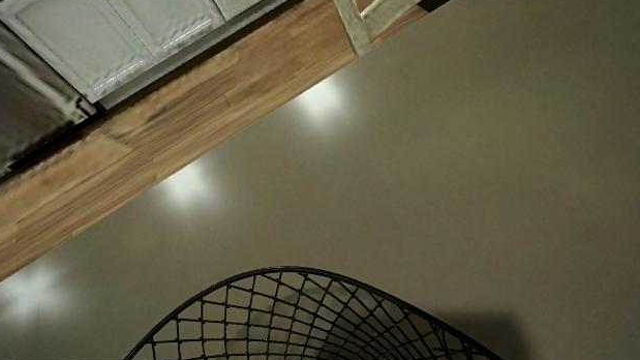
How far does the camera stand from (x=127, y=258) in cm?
35.4

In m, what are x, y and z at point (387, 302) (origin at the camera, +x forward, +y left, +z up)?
(0.257, -0.043, -0.078)

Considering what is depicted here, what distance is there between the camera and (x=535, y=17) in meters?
0.354

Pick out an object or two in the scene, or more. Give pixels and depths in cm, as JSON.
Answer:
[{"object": "black mesh basket", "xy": [444, 325], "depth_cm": 14.3}]

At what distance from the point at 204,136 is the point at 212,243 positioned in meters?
1.661

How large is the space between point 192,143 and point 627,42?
5.919 ft

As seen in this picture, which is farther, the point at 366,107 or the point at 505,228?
the point at 366,107

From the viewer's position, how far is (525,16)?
358 mm

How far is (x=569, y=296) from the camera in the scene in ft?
0.738

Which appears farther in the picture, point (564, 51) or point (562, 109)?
point (564, 51)

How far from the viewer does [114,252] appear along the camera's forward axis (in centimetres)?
36.3

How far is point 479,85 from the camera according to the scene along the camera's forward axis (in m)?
0.331

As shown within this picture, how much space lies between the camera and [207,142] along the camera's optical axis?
73.69 inches

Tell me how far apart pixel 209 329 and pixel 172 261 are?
0.076 meters

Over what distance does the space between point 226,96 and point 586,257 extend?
1951 millimetres

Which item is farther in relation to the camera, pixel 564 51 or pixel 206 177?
pixel 206 177

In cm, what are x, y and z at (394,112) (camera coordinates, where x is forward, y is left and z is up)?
(34.6, -6.4, 5.8)

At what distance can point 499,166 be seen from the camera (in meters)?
0.284
